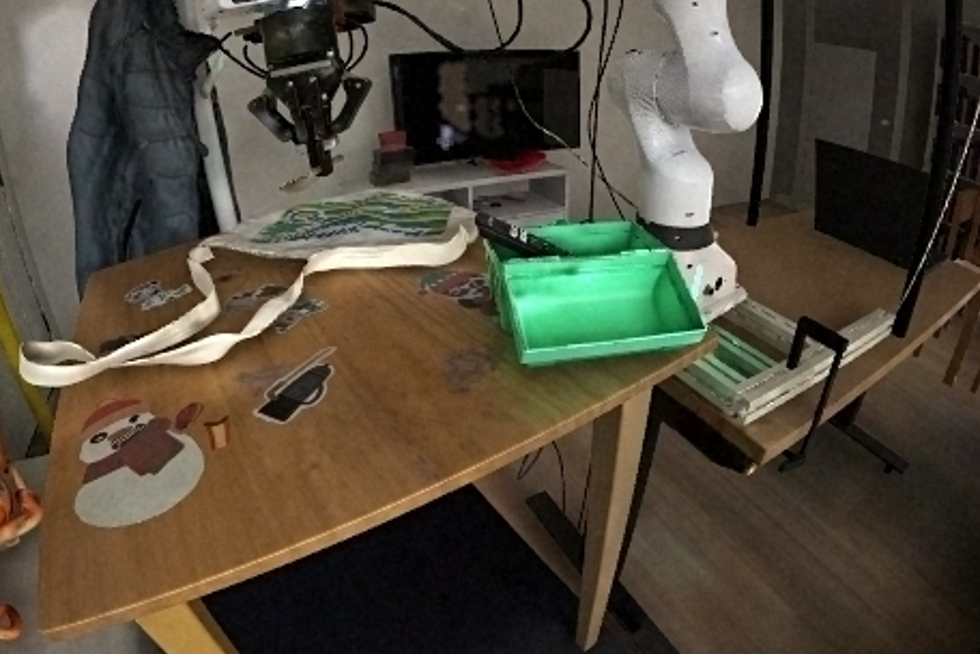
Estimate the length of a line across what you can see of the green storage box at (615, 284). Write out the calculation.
Physical size ≈ 15.4 cm
Edges: (492, 300), (683, 276)
Size in the image = √((683 - 492)² + (300 - 276)²) = 193 px
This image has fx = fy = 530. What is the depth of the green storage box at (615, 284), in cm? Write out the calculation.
Depth = focal length × physical size / size in the image = 530 × 15.4 / 193 = 42.3 cm
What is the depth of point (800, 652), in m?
0.915
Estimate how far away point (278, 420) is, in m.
0.332
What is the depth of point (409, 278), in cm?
51.8
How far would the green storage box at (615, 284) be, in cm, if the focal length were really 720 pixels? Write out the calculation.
Depth = focal length × physical size / size in the image = 720 × 15.4 / 193 = 57.5 cm
